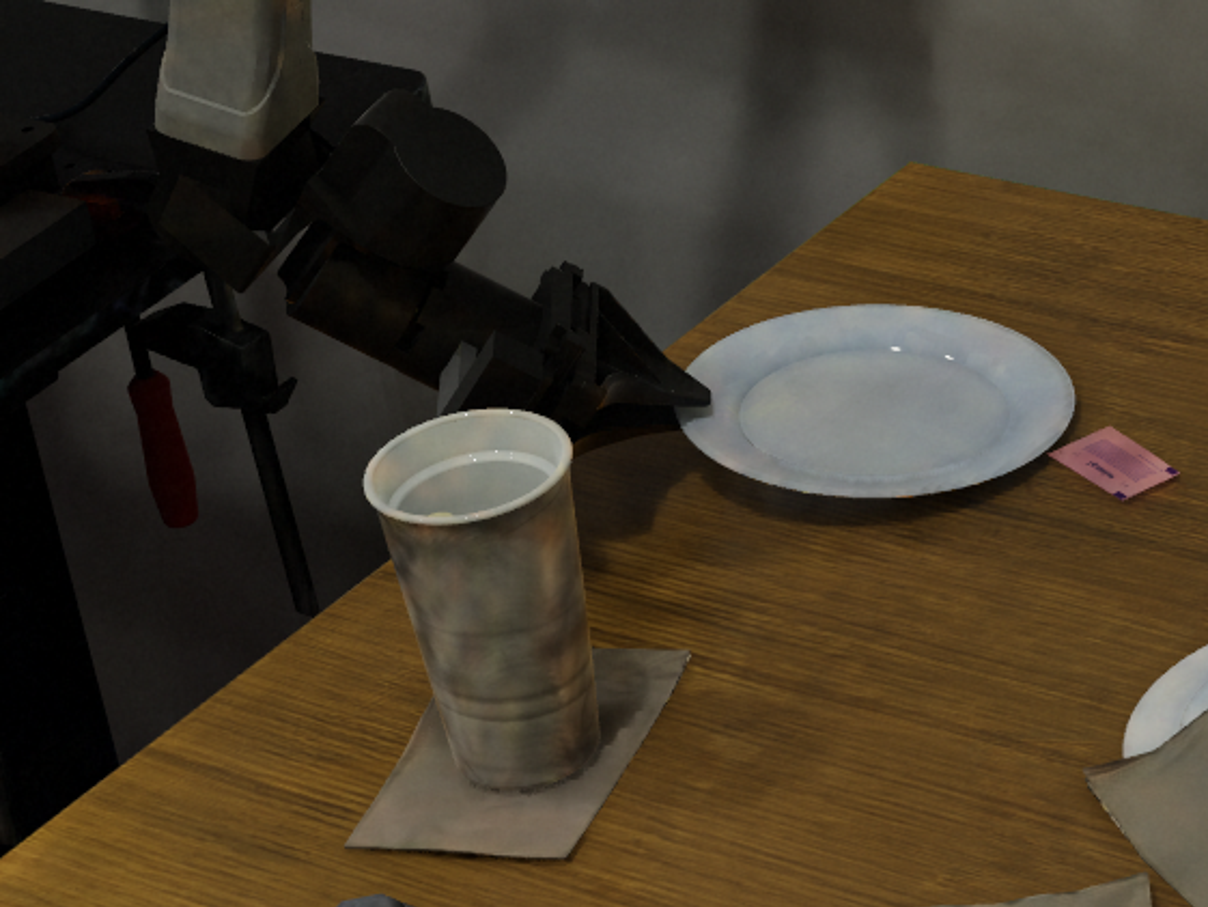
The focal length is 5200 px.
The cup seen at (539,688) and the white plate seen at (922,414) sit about 0.3 meters from each other.
